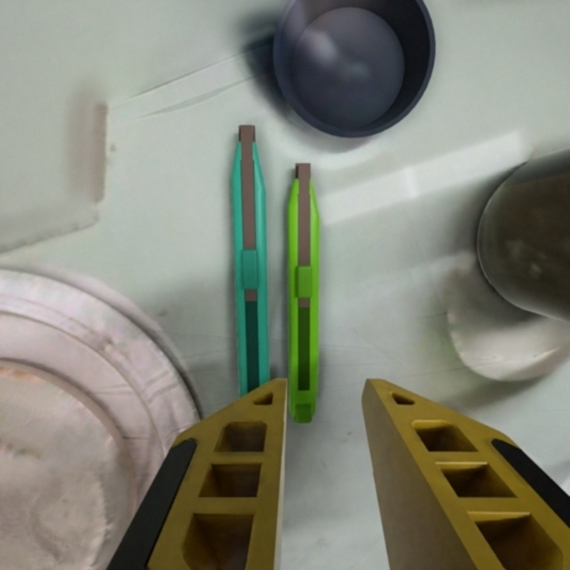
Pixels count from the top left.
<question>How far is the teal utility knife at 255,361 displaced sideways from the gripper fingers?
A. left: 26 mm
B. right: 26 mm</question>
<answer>A.</answer>
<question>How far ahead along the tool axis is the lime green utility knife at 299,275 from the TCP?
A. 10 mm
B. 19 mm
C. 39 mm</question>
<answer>C.</answer>
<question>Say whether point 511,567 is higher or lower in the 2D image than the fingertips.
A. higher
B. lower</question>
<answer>B.</answer>
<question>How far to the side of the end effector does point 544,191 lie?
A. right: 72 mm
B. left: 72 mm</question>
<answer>A.</answer>
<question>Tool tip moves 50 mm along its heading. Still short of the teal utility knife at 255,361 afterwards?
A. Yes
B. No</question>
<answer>B.</answer>
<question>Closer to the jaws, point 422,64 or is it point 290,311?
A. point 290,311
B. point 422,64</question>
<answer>A.</answer>
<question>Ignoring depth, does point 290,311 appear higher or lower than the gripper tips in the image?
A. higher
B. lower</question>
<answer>A.</answer>
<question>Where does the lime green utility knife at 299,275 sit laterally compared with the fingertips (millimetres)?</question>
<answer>Left: 8 mm.</answer>
